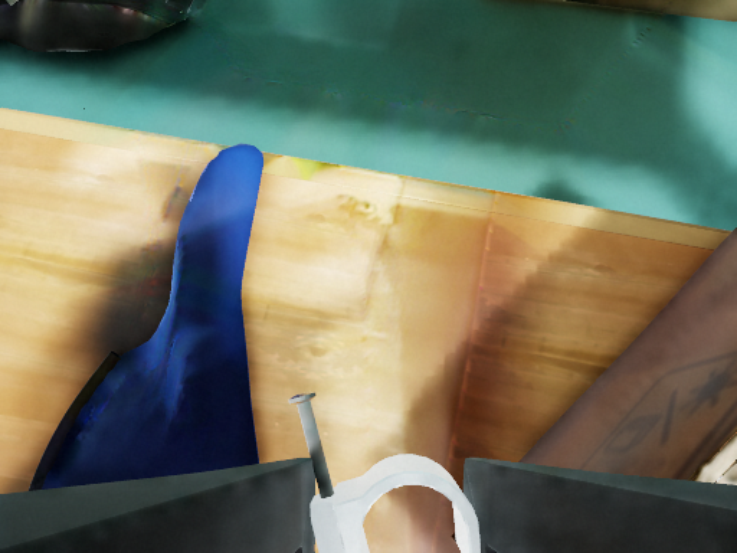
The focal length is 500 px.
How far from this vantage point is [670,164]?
38.2 cm

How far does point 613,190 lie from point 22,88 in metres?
0.48

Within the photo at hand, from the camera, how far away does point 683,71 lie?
0.40 metres

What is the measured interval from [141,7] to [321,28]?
146 millimetres

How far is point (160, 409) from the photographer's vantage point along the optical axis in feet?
0.70

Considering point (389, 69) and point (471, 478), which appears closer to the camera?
point (471, 478)

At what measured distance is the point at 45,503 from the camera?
1.01 inches

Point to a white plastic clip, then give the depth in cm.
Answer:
(341, 523), 6.7 cm

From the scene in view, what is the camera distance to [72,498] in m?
0.03

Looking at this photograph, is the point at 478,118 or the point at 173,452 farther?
the point at 478,118

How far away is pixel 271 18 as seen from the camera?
426mm

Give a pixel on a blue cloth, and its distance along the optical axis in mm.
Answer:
(182, 406), 212 mm

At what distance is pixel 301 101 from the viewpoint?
0.40 meters

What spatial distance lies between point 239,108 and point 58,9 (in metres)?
0.15

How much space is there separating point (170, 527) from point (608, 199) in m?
0.40

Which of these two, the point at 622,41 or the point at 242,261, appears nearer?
the point at 242,261

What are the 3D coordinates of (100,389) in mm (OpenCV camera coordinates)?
(-117, 49, 220)

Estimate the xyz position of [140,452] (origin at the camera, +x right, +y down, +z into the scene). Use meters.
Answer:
(-0.096, 0.074, 0.212)

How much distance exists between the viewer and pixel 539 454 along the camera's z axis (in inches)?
7.89
